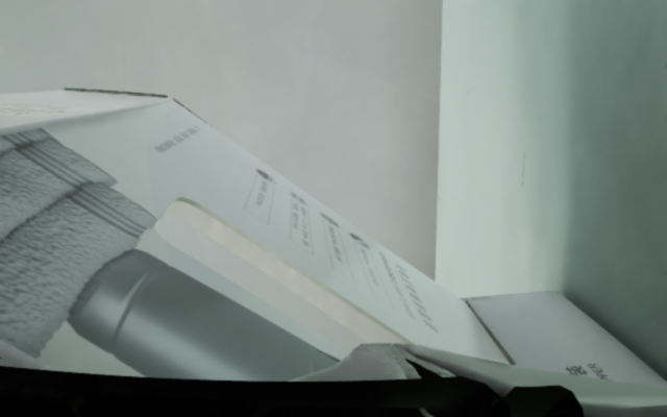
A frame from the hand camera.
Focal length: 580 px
(1) distance camera the point at (31, 225)
Give it in cm. Answer in a sentence.
Solution: Seen from the camera, the point at (31, 225) lies at a depth of 10.9cm.
(2) What distance is the point at (252, 328) from the camera at? Give it in cm. Answer in a sentence.
Solution: The camera is separated from the point at (252, 328) by 12.8cm.
(3) What's the camera-distance offset of the point at (264, 178) beyond the point at (188, 181)? Give it in cm. Answer in a sentence.
Solution: The distance from the camera to the point at (264, 178) exceeds that to the point at (188, 181) by 9.0cm.
(4) Along the viewing direction, how far away is the point at (498, 351)? Give it in cm. Answer in a sentence.
Solution: The point at (498, 351) lies at roughly 28.4cm from the camera.
(5) Do you think the point at (97, 194) or the point at (190, 178) is closer to the camera? Answer in a sentence.
Solution: Depth-wise, of the point at (97, 194) and the point at (190, 178), the nearer is the point at (97, 194).
(6) Could you tell me how far apart the point at (190, 178) and the point at (252, 328) really are? Give it in cm. Answer in a sentence.
Solution: The real-world distance between the point at (190, 178) and the point at (252, 328) is approximately 9.2cm.
(7) dist the point at (31, 225) to the point at (264, 178)? Give it in cm. Tell me briefly.
Solution: Straight-line distance, the point at (31, 225) to the point at (264, 178): 18.3cm.
